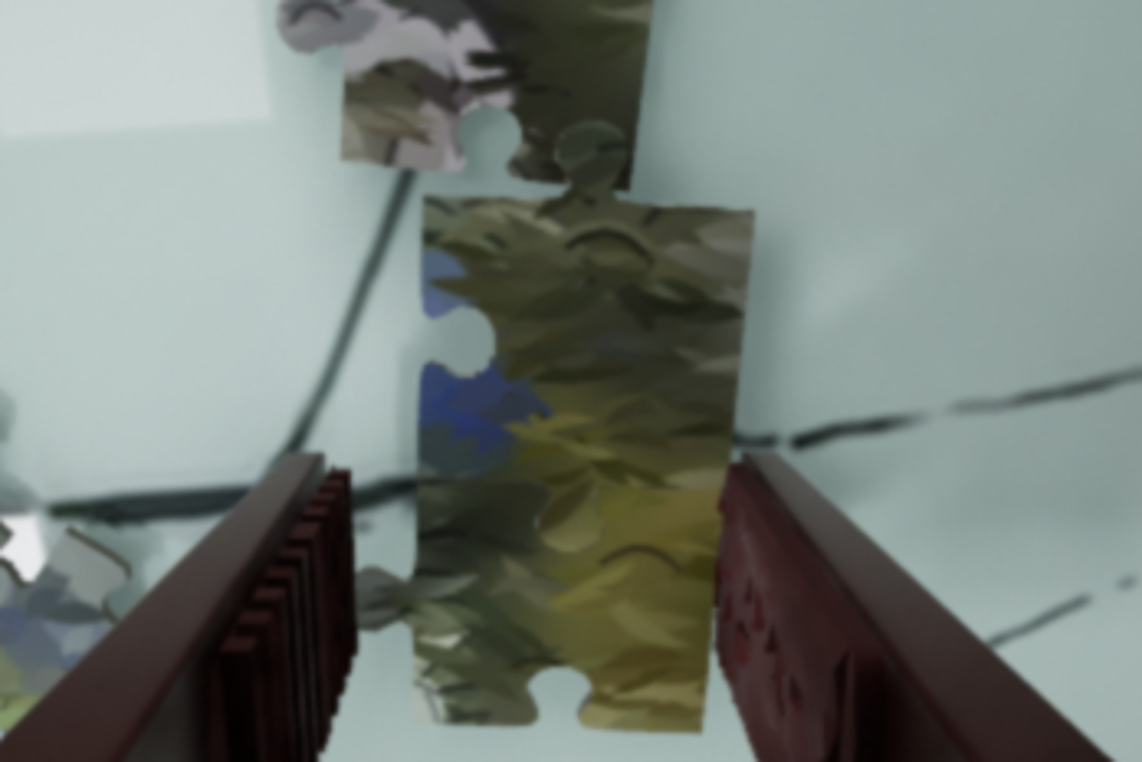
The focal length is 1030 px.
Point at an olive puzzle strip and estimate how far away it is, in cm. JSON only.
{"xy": [628, 428], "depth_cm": 10.2}
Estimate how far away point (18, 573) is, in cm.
12.4
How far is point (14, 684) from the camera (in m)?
0.13
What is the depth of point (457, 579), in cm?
10.7
